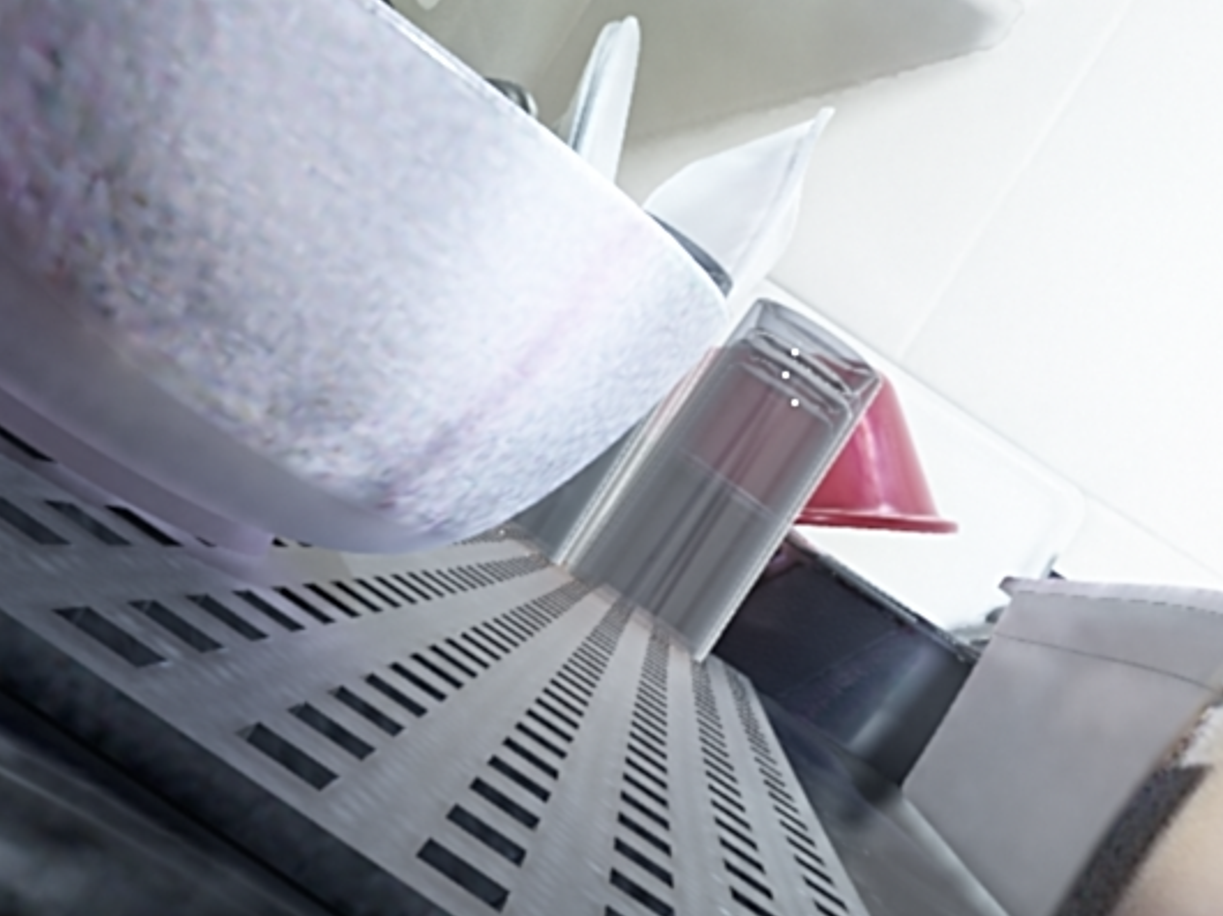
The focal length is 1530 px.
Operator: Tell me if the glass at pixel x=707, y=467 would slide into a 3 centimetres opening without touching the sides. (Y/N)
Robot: N
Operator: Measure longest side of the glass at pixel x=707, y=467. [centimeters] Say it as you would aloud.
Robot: thirteen centimetres
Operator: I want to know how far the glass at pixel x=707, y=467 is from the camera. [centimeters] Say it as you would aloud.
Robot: fifty-five centimetres
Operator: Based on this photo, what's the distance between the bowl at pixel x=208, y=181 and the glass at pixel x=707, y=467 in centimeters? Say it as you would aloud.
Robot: forty-two centimetres
